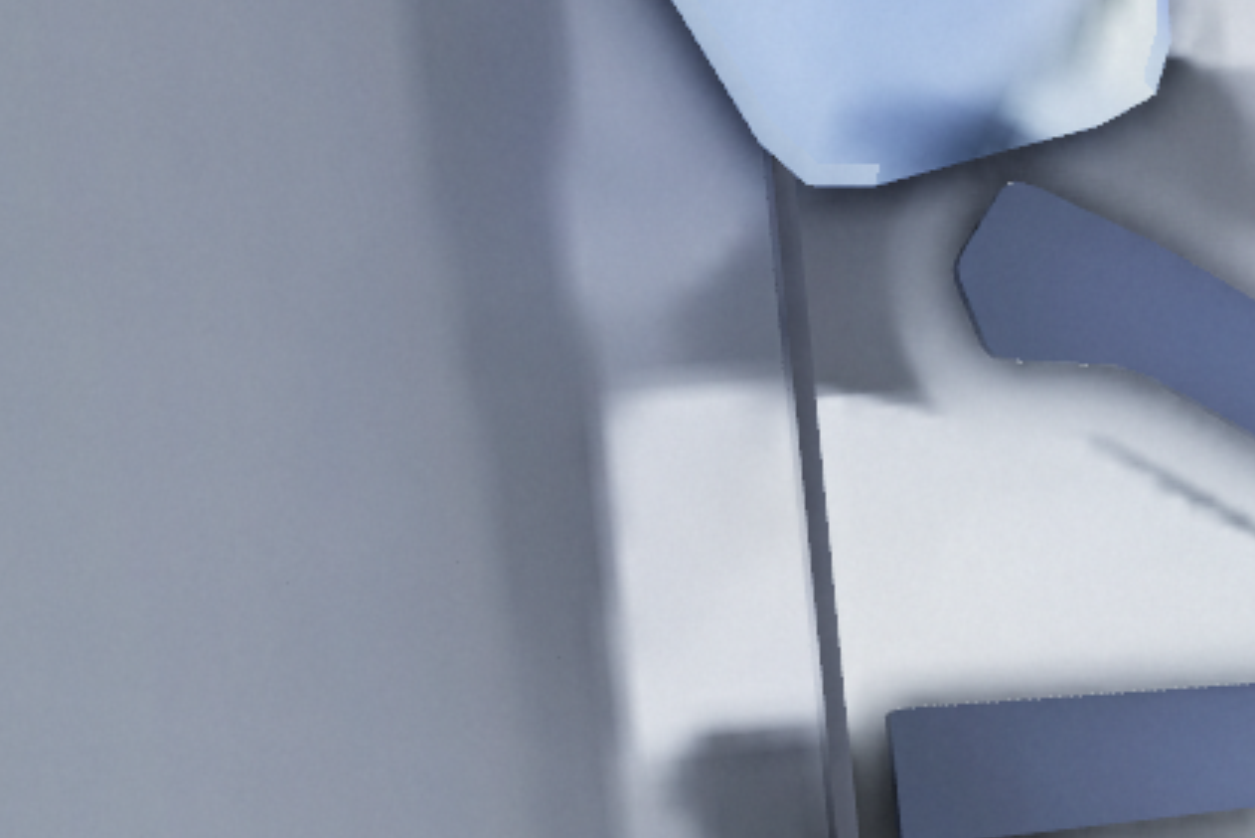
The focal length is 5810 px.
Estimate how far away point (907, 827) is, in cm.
119.2
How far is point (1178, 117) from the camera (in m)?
1.212
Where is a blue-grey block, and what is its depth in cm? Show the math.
Location: (979, 776)
Opposite edges: (1095, 695), (1107, 822)
Span in pixels = sqrt((1107 - 1095)^2 + (822 - 695)^2) = 128 px
Actual span: about 2.6 cm
Depth = focal length * actual span / span in pixels = 5810 * 2.6 / 128 = 118.0 cm
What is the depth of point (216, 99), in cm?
116.5
